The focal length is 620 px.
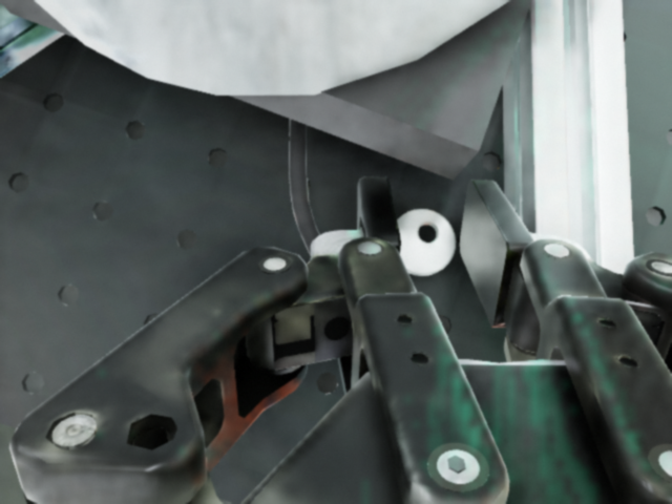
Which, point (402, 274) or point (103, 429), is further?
point (402, 274)

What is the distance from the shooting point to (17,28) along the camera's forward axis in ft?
0.577

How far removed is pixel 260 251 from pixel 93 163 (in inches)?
3.40

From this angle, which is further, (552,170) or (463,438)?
(552,170)

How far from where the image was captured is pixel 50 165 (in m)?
0.178

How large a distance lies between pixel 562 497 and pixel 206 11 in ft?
0.323

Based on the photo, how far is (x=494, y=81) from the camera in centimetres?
14.0

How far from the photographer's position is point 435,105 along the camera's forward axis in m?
0.139

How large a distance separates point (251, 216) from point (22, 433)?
0.353 feet

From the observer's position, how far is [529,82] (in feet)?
0.527

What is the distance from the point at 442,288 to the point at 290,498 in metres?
0.112

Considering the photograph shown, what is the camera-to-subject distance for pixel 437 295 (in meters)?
0.177

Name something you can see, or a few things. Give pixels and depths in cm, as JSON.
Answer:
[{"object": "white disc", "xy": [418, 254], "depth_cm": 17.4}]

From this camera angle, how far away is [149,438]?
0.081 metres

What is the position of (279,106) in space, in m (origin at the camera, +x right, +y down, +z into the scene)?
(-0.014, -0.037, 0.156)

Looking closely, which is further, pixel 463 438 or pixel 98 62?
pixel 98 62

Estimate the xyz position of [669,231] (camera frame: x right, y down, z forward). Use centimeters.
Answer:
(9.8, -0.6, 18.2)

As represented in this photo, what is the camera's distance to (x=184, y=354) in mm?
90
